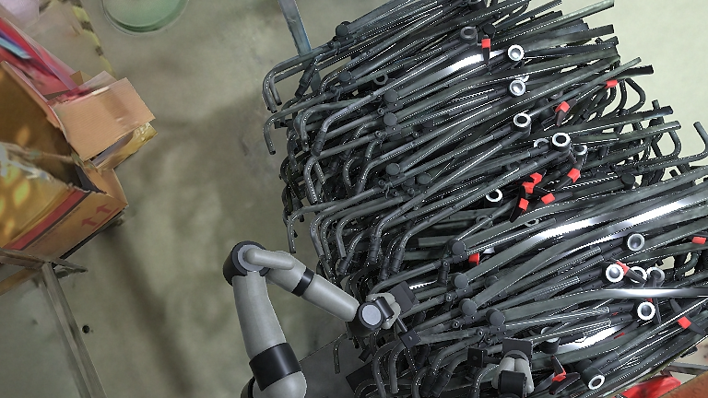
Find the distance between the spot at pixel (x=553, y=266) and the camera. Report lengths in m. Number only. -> 1.65
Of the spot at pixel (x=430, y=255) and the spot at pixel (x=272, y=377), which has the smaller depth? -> spot at pixel (x=272, y=377)
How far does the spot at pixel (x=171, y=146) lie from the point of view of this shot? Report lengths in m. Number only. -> 2.81
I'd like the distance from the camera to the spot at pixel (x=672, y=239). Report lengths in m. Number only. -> 1.68
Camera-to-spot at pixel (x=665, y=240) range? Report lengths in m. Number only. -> 1.68
